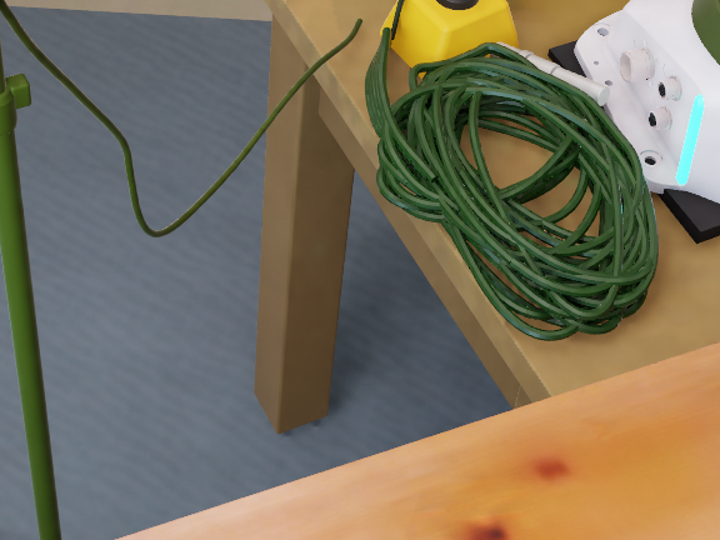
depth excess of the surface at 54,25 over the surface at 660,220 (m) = 0.96
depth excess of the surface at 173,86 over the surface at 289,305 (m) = 0.51
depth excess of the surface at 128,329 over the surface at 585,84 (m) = 0.63
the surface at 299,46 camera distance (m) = 1.29
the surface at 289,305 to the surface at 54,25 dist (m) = 0.74
